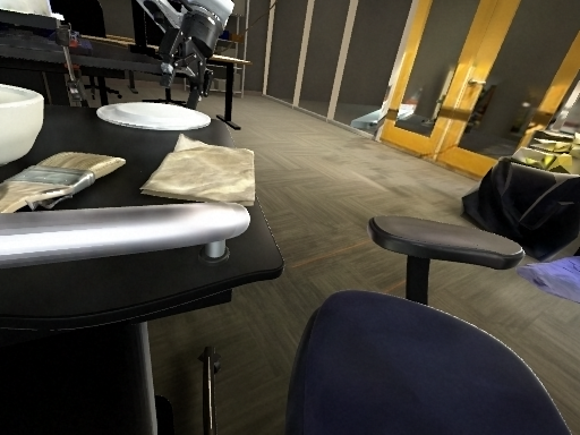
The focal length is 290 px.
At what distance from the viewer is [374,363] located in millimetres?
386

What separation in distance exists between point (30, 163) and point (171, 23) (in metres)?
0.47

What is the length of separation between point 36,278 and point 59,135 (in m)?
0.30

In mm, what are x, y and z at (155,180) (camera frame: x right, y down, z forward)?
(-136, -37, 292)

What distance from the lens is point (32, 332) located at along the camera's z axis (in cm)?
16.0

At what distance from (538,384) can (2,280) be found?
591 mm

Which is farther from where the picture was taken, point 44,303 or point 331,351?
point 331,351

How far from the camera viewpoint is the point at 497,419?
0.35 m

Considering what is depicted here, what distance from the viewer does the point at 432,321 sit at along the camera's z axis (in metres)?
0.47

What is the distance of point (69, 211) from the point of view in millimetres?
74

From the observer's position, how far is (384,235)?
45.0 centimetres

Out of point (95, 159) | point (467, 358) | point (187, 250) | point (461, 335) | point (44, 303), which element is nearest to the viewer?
point (44, 303)

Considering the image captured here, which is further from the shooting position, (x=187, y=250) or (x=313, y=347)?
(x=313, y=347)

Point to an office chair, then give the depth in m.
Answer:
(380, 340), 0.421 m

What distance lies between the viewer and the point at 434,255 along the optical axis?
17.39 inches

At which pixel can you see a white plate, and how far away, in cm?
[165,116], 50.6 cm

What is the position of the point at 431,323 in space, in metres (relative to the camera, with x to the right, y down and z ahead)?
(0.227, 0.171, 0.464)

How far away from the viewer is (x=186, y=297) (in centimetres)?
17.9

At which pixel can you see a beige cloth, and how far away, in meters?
(189, 161), 0.347 meters

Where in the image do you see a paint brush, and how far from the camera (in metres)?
(50,185), 0.241 metres

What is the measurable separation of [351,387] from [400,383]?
0.07 meters
